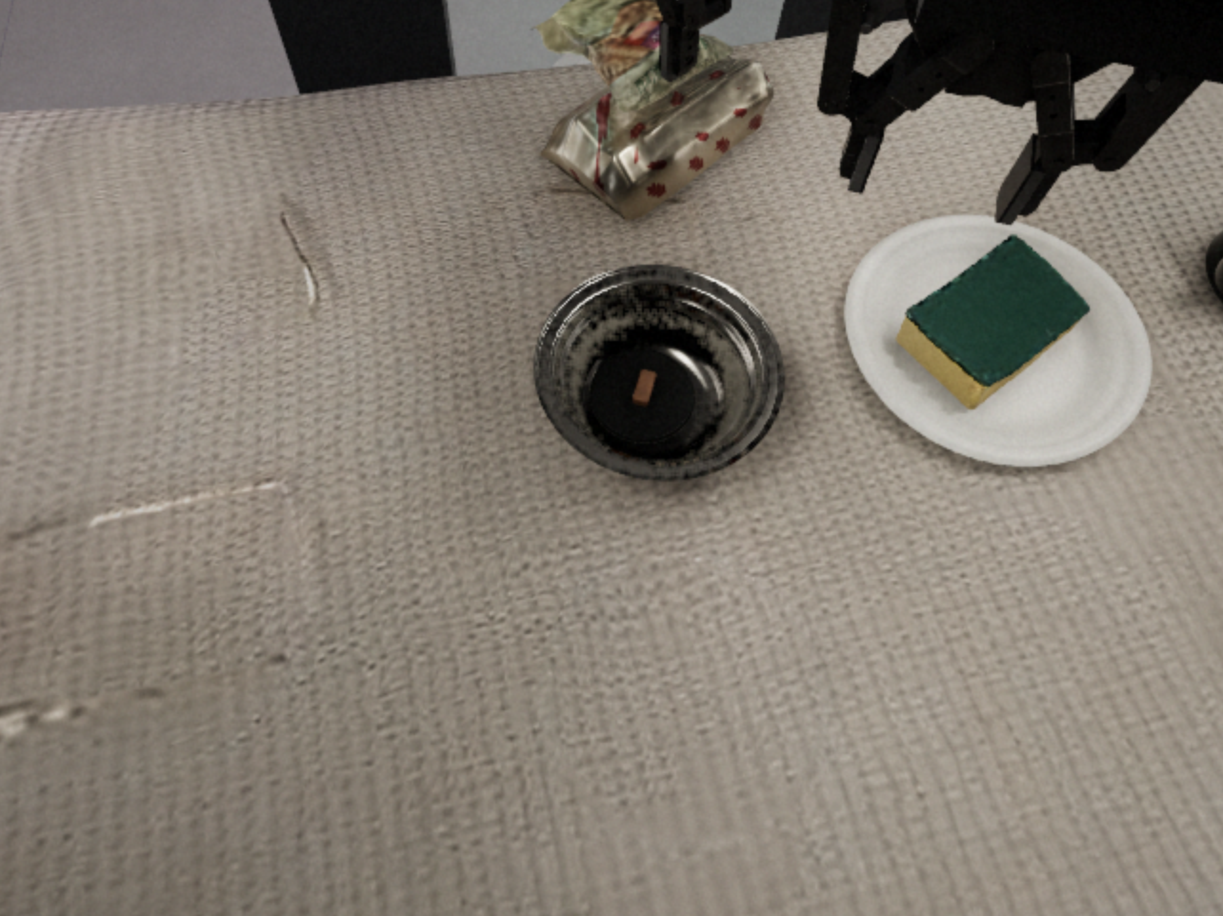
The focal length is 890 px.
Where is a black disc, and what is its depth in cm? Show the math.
Position in the image: (633, 410)
Edges: (589, 396), (695, 396)
Size in the image = 695 - 589 = 106 px
True size ≈ 5.9 cm
Depth = focal length * true size / size in the image = 890 * 5.9 / 106 = 49.5 cm
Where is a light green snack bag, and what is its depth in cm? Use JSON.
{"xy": [595, 19], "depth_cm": 52.8}
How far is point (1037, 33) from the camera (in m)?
0.256
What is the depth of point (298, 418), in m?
0.503
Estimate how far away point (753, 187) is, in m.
0.595
